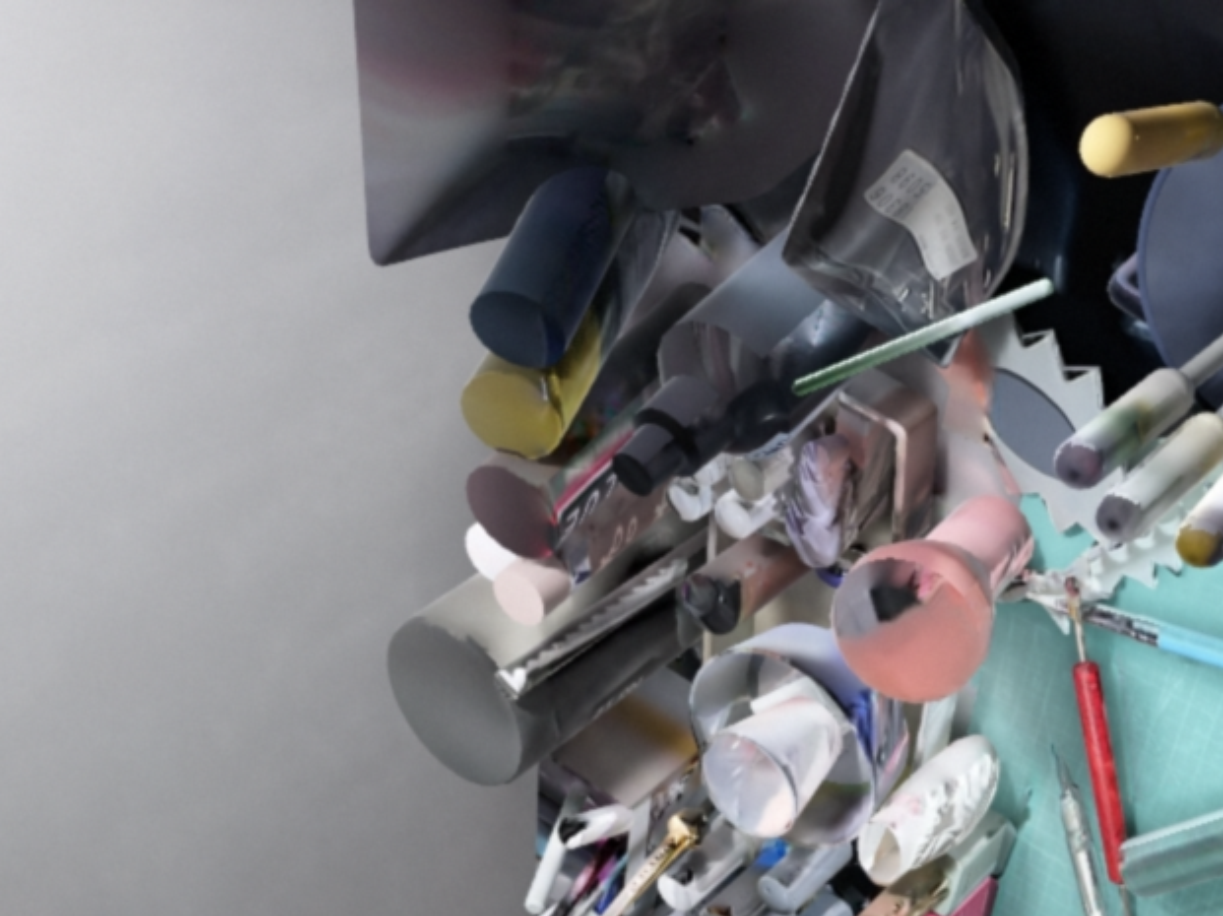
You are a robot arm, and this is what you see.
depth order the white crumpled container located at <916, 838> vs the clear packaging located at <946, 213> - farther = white crumpled container
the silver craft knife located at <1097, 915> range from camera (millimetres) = 682
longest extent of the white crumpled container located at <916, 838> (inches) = 2.6
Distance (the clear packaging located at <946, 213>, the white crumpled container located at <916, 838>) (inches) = 9.0
